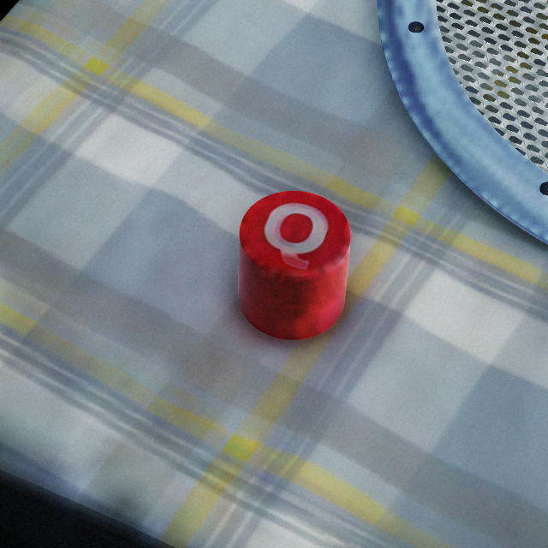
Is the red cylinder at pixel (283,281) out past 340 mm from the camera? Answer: Yes
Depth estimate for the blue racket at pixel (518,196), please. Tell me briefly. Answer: I'd say 489 mm.
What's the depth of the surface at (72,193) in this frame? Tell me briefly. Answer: 501 mm from the camera.
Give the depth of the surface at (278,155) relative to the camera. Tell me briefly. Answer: 514 mm or so.
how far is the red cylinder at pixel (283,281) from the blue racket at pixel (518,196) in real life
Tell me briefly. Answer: It's about 80 mm.
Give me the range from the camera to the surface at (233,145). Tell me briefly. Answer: I'd say 516 mm.
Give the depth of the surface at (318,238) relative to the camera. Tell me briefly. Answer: About 456 mm from the camera.
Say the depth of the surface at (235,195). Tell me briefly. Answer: It's 504 mm away.
